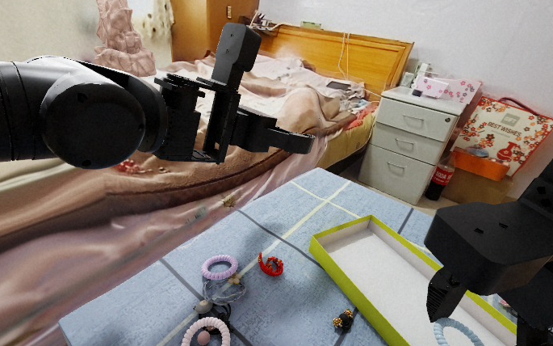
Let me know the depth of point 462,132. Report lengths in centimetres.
157.5cm
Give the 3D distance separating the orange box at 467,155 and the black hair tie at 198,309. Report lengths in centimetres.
174.2cm
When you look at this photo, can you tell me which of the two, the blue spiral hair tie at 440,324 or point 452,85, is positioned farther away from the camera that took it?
Point 452,85
